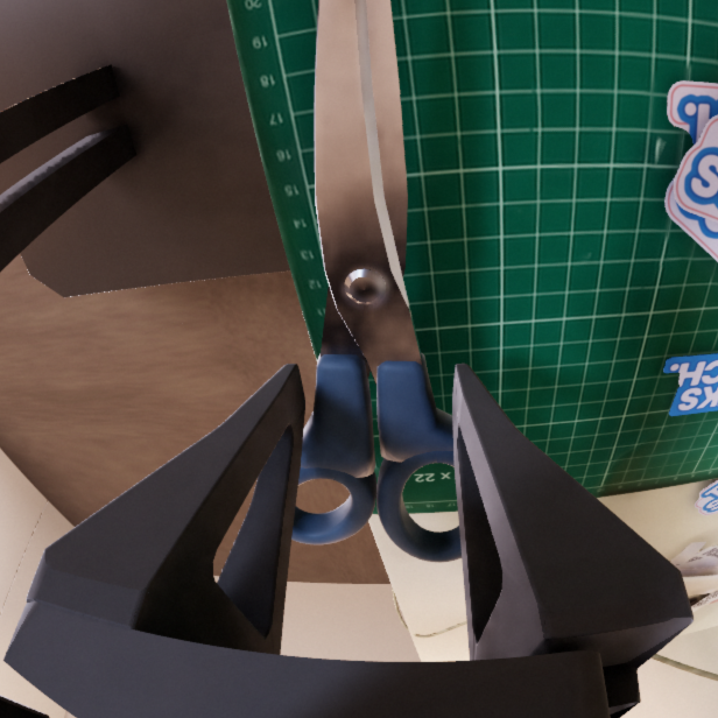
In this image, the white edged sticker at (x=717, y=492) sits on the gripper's right.
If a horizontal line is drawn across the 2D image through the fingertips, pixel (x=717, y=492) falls below it.
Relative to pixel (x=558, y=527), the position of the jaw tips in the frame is higher.
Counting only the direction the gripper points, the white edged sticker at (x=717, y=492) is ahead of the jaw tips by 3.0 cm.
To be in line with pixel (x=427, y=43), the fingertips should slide 1.2 cm to the right.
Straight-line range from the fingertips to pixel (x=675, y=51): 11.3 cm.
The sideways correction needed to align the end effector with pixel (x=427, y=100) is 1.2 cm to the right.
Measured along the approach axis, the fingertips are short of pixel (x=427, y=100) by 3.3 cm.
